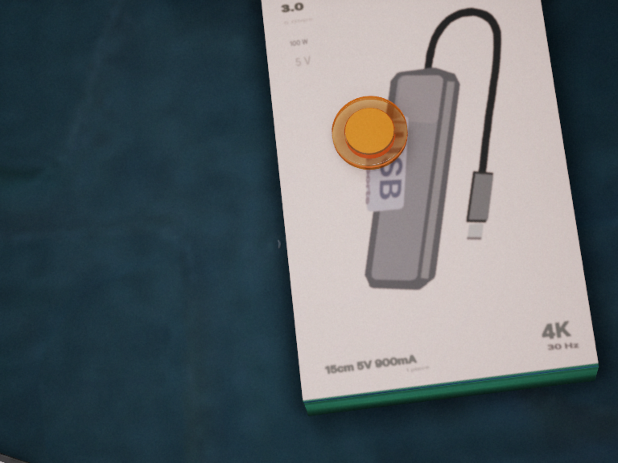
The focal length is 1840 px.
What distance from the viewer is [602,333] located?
71.0 cm

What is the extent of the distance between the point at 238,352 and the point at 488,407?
0.099 meters

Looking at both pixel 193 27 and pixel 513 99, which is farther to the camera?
pixel 193 27

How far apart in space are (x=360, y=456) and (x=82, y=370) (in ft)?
0.375

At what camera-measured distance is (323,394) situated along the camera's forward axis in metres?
0.687

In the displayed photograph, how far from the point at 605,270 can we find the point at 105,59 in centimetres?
22.3

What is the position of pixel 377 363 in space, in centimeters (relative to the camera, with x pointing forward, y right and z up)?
(68.9, 2.6, -5.0)

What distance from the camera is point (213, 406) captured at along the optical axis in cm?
71.3

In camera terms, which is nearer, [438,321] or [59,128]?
[438,321]

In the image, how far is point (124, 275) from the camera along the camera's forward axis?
0.733m

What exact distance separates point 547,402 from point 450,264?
0.065 meters

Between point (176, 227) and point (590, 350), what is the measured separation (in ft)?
0.565

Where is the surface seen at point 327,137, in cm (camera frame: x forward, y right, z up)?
(71.9, 0.7, 3.7)

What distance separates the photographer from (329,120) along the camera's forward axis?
0.721 metres

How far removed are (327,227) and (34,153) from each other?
131 mm

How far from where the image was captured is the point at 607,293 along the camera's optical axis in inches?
28.13

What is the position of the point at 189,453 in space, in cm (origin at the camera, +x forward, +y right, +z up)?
(70.8, -4.6, -8.5)

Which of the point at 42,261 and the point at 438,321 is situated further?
the point at 42,261

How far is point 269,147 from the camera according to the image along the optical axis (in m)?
0.745

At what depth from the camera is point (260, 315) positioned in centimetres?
72.3

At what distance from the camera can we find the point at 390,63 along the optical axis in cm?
72.7
